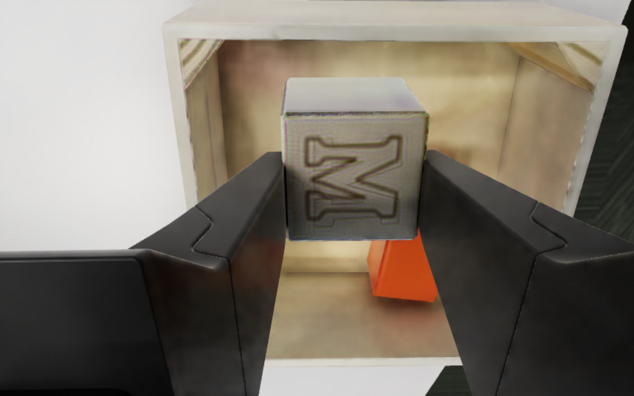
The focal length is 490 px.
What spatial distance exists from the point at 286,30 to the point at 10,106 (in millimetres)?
141

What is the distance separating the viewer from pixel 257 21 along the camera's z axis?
0.137 meters

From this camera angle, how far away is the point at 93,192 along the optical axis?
22.8cm

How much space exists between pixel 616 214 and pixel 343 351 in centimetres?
113.3

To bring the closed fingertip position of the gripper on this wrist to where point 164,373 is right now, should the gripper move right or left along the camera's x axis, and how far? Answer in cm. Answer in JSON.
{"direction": "left", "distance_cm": 1.9}

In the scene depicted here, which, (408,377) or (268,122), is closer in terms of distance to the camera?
(268,122)

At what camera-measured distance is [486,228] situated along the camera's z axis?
75 mm

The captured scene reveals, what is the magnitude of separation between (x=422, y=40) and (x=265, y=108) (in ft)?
0.280

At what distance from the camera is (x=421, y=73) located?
0.200m

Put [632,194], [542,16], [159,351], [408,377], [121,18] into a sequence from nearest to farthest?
[159,351] → [542,16] → [121,18] → [408,377] → [632,194]

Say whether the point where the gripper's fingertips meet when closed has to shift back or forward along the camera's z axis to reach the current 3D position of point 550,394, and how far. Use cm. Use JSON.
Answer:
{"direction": "back", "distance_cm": 5.1}

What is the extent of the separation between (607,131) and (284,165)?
1112mm

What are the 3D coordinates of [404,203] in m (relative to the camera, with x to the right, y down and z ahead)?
(0.019, 0.001, 0.105)

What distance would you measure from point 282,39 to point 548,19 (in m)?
0.080

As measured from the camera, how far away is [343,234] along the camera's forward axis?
0.109 meters

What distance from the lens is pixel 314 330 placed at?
0.208 m

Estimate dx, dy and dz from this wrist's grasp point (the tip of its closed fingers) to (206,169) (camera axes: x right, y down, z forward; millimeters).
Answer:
(-45, -4, 62)

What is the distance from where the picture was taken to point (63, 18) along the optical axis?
0.192m

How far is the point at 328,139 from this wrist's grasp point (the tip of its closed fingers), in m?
0.016

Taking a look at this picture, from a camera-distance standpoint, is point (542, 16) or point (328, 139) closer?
point (328, 139)

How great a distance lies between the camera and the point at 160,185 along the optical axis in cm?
22.6

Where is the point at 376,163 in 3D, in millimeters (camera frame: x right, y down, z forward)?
(12, -7, 101)

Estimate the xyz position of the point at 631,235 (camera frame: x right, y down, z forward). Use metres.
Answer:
(0.731, 0.087, 1.140)

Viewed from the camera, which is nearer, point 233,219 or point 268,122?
point 233,219

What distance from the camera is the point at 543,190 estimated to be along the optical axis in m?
0.178

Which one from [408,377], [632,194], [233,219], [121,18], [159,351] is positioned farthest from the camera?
[632,194]

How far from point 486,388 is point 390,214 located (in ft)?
0.131
